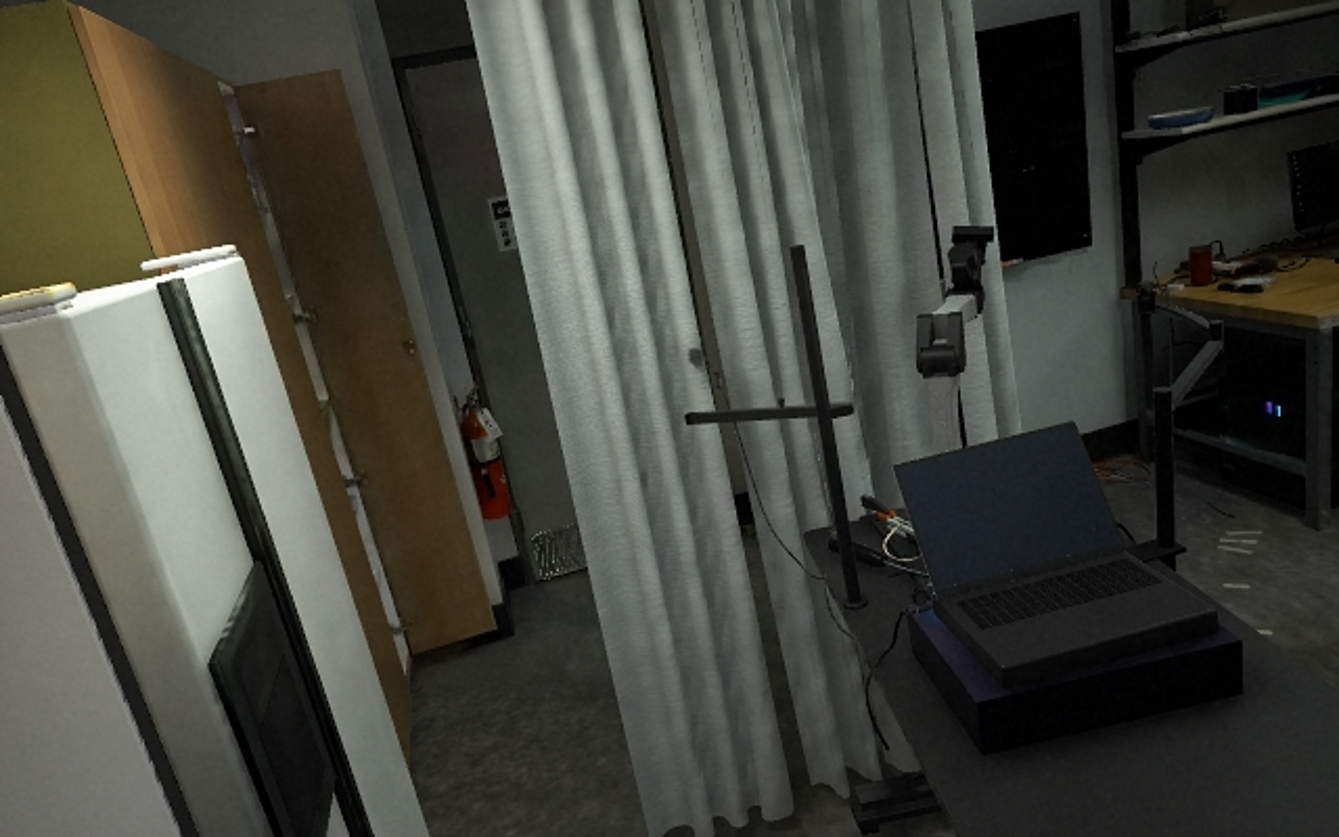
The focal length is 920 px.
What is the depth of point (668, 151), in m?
3.689
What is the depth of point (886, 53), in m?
2.242
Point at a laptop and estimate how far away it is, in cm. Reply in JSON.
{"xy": [1061, 574], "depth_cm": 151.6}
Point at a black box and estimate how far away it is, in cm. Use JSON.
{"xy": [978, 710], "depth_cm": 131.5}
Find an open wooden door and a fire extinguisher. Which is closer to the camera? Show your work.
Open wooden door: at (350, 333), depth ≈ 306.6 cm
Fire extinguisher: at (478, 434), depth ≈ 350.8 cm
Compare the depths: 306.6 < 350.8
Closer to the camera: open wooden door
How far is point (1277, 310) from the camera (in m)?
3.158
